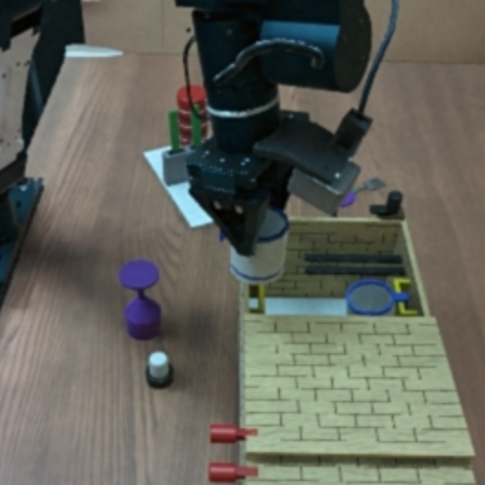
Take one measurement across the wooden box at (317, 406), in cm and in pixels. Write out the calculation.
Physical span: about 22.8 cm
Edge pixels: (210, 433), (451, 374)
Apparent span = sqrt((451 - 210)^2 + (433 - 374)^2) = 248 px
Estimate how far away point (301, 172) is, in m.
0.532
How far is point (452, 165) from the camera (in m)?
1.124
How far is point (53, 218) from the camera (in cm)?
102.5
